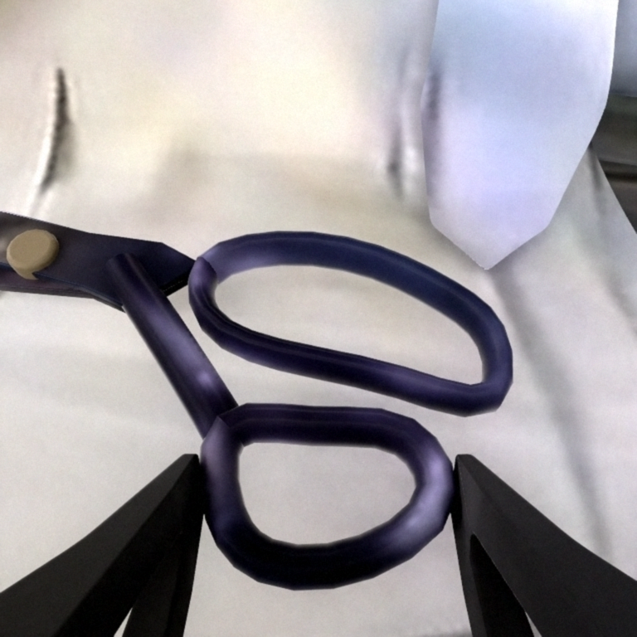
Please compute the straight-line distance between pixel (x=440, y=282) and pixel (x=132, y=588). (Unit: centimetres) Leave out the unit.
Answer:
8.6
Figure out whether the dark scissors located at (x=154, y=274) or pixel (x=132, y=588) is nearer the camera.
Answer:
pixel (x=132, y=588)
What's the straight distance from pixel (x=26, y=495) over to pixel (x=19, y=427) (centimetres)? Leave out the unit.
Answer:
2.2
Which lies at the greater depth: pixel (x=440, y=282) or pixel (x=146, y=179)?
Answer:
pixel (x=146, y=179)
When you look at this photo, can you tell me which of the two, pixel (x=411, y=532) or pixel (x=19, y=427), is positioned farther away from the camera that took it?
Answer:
pixel (x=19, y=427)
